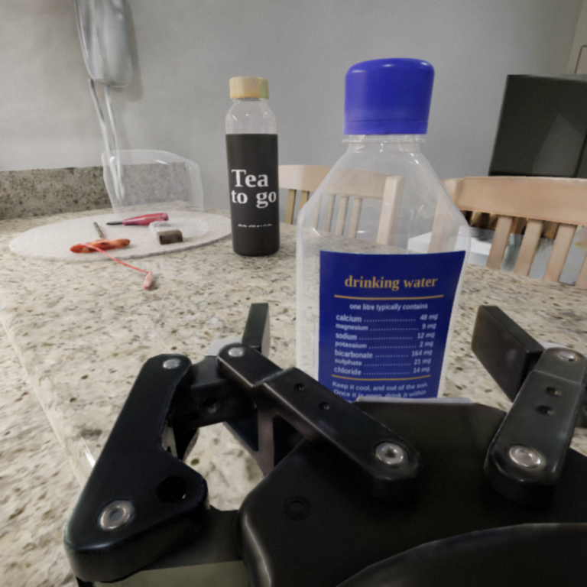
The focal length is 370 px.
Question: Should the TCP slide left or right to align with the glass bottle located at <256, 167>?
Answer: left

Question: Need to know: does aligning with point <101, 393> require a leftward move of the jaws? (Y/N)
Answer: Y

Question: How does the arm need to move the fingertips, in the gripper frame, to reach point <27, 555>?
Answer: 223 millimeters to the left, 201 millimeters down, 15 millimeters forward

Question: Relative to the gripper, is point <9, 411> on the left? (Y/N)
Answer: Y

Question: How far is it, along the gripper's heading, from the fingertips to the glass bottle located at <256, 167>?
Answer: 356 millimeters

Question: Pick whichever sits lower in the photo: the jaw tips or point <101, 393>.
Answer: point <101, 393>

